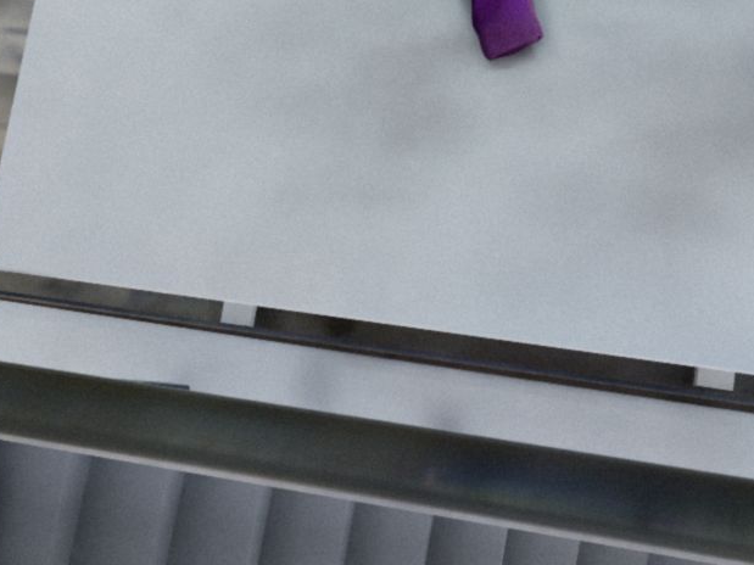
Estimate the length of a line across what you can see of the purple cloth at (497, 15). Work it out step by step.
Real size ≈ 7.7 cm
Endpoints: (472, 21), (534, 7)
Size in the image = √((534 − 472)² + (21 − 7)²) = 64 px
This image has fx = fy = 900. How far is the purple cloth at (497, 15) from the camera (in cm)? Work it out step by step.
Depth = focal length × real size ÷ size in the image = 900 × 7.7 ÷ 64 = 108.3 cm
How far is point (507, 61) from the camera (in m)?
1.113
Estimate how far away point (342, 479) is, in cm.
82.3
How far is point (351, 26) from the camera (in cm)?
115.6
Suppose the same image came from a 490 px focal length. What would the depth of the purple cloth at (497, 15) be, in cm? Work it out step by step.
Depth = focal length × real size ÷ size in the image = 490 × 7.7 ÷ 64 = 59.0 cm
